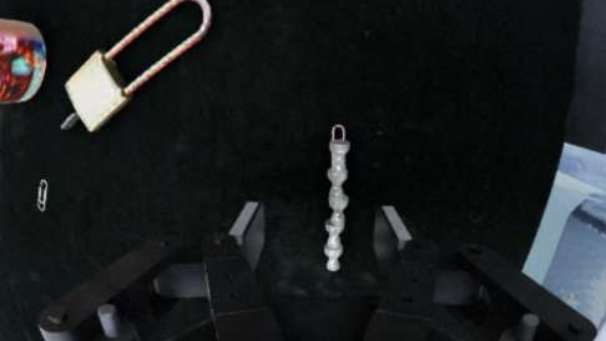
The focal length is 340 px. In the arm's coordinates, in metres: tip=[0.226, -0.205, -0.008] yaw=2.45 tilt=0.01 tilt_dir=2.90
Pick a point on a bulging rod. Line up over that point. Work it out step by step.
Bulging rod: pixel (336, 194)
Going straight down, the gripper lands at: (318, 194)
Error right in the picture ≈ 0.008 m
Error up in the picture ≈ 0.004 m
Picture right, in the arm's axes = (cos(yaw), sin(yaw)) = (cos(2.45), sin(2.45)) = (-0.770, 0.638)
Picture up, in the arm's axes = (-sin(yaw), cos(yaw)) = (-0.638, -0.770)
Move = error right × picture right + error up × picture up = 0.008 × (-0.770, 0.638) + 0.004 × (-0.638, -0.770) = (-0.009, 0.002) m
Goal = tip + move = (0.226, -0.205) + (-0.009, 0.002) = (0.217, -0.203) m
Length of the move = √((-0.009)² + 0.002²) = 0.009 m
Already lined up (within 0.02 m)? 0.009 < 0.02, so yes
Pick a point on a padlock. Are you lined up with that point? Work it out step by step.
Padlock: pixel (106, 96)
Going straight down, the gripper lands at: (318, 194)
Error right in the picture ≈ -0.127 m
Error up in the picture ≈ 0.055 m
Picture right, in the arm's axes = (cos(yaw), sin(yaw)) = (cos(2.45), sin(2.45)) = (-0.770, 0.638)
Picture up, in the arm's axes = (-sin(yaw), cos(yaw)) = (-0.638, -0.770)
Move = error right × picture right + error up × picture up = -0.127 × (-0.770, 0.638) + 0.055 × (-0.638, -0.770) = (0.063, -0.123) m
Goal = tip + move = (0.226, -0.205) + (0.063, -0.123) = (0.289, -0.328) m
Length of the move = √(0.063² + (-0.123)²) = 0.138 m
Lined up (within 0.02 m)? 0.138 ≥ 0.02, so no
